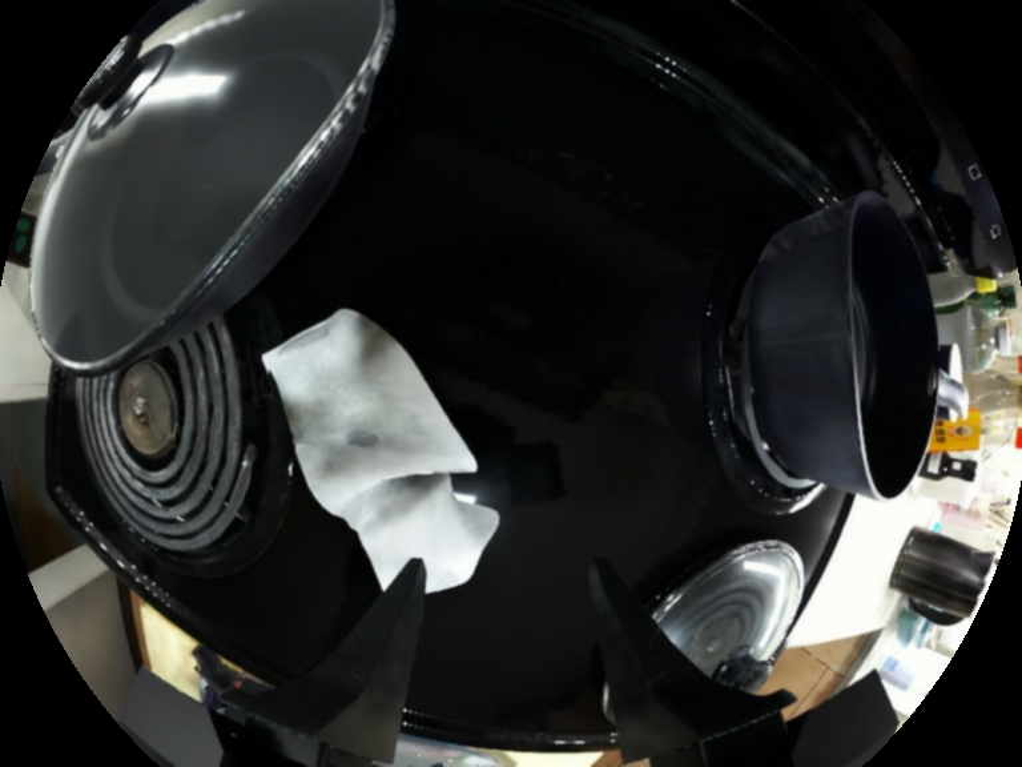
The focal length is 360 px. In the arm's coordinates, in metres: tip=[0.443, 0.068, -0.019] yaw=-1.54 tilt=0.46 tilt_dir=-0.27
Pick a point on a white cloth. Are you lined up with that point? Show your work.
White cloth: pixel (340, 382)
Spot straight below the gripper: (494, 517)
Gap right in the picture ≈ -0.073 m
Gap up in the picture ≈ 0.063 m
Picture right, in the arm's axes = (cos(yaw), sin(yaw)) = (cos(-1.54), sin(-1.54)) = (0.031, -1.000)
Picture up, in the arm's axes = (-sin(yaw), cos(yaw)) = (1.000, 0.031)
Move = gap right * picture right + gap up * picture up = -0.073 * (0.031, -1.000) + 0.063 * (1.000, 0.031) = (0.061, 0.075) m
New position = tip + move = (0.443, 0.068) + (0.061, 0.075) = (0.504, 0.143) m
Length of the move = sqrt(0.061^2 + 0.075^2) = 0.097 m
Lined up (within 0.02 m)? 0.097 >= 0.02, so no
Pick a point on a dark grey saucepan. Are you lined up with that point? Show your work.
Dark grey saucepan: pixel (860, 394)
Spot straight below the gripper: (494, 517)
Gap right in the picture ≈ 0.324 m
Gap up in the picture ≈ 0.050 m
Picture right, in the arm's axes = (cos(yaw), sin(yaw)) = (cos(-1.54), sin(-1.54)) = (0.031, -1.000)
Picture up, in the arm's axes = (-sin(yaw), cos(yaw)) = (1.000, 0.031)
Move = gap right * picture right + gap up * picture up = 0.324 * (0.031, -1.000) + 0.050 * (1.000, 0.031) = (0.060, -0.322) m
New position = tip + move = (0.443, 0.068) + (0.060, -0.322) = (0.503, -0.254) m
Length of the move = sqrt(0.060^2 + (-0.322)^2) = 0.328 m
Lined up (within 0.02 m)? 0.328 >= 0.02, so no
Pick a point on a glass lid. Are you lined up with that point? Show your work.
Glass lid: pixel (172, 203)
Spot straight below the gripper: (494, 517)
Gap right in the picture ≈ -0.120 m
Gap up in the picture ≈ 0.127 m
Picture right, in the arm's axes = (cos(yaw), sin(yaw)) = (cos(-1.54), sin(-1.54)) = (0.031, -1.000)
Picture up, in the arm's axes = (-sin(yaw), cos(yaw)) = (1.000, 0.031)
Move = gap right * picture right + gap up * picture up = -0.120 * (0.031, -1.000) + 0.127 * (1.000, 0.031) = (0.123, 0.124) m
New position = tip + move = (0.443, 0.068) + (0.123, 0.124) = (0.566, 0.192) m
Length of the move = sqrt(0.123^2 + 0.124^2) = 0.175 m
Lined up (within 0.02 m)? 0.175 >= 0.02, so no
